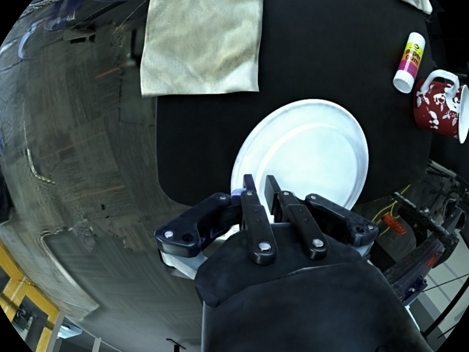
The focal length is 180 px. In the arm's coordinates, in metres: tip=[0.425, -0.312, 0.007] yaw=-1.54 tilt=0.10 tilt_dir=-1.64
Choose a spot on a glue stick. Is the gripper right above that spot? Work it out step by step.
Glue stick: at (409, 65)
Going straight down, the gripper lands at: (252, 176)
Gap right in the image ≈ 0.213 m
Gap up in the image ≈ 0.170 m
Image right, in the arm's axes = (cos(yaw), sin(yaw)) = (cos(-1.54), sin(-1.54)) = (0.031, -1.000)
Image up, in the arm's axes = (-sin(yaw), cos(yaw)) = (1.000, 0.031)
Move = gap right × image right + gap up × image up = 0.213 × (0.031, -1.000) + 0.170 × (1.000, 0.031) = (0.177, -0.208) m
Target = tip + move = (0.425, -0.312) + (0.177, -0.208) = (0.602, -0.520) m
Distance to move = √(0.177² + (-0.208)²) = 0.273 m
Lined up (within 0.02 m)? 0.273 ≥ 0.02, so no
